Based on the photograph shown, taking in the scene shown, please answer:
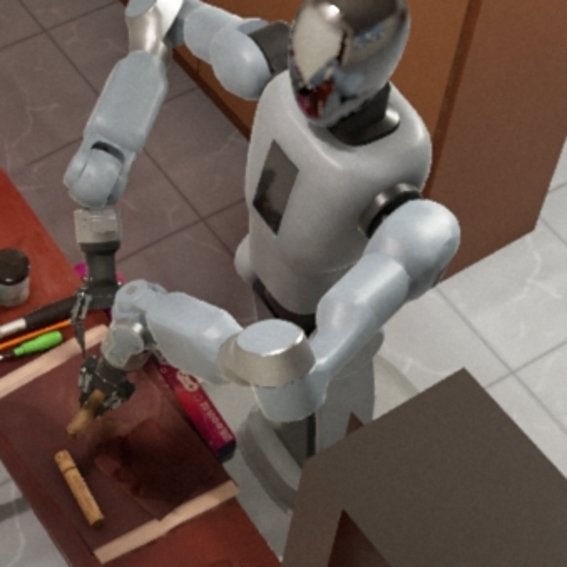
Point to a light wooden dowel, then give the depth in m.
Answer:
(69, 469), 2.838 m

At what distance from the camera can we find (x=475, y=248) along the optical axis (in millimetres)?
4048

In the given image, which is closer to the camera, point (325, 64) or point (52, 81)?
point (325, 64)

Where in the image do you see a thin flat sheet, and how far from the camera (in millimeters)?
(164, 467), 2885 millimeters

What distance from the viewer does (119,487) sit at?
285.6 centimetres

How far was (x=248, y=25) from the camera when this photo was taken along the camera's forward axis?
2758 mm

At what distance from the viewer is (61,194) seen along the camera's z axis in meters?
4.105

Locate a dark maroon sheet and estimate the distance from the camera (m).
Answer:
(22, 422), 2.909 m

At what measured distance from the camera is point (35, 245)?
3144mm

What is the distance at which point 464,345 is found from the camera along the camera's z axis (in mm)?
3968

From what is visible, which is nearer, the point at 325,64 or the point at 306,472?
the point at 306,472

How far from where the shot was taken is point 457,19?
130.16 inches

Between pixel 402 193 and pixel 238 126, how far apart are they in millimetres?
1770

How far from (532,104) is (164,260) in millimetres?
919

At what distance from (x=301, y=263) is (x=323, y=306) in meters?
0.286

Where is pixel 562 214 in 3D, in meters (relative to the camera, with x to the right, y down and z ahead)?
(0.670, -0.165, 4.232)

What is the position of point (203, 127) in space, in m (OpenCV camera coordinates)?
(-0.197, -0.381, 4.279)

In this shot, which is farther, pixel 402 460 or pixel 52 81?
pixel 52 81

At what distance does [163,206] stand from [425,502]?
2847 mm

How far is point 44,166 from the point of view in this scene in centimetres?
415.2
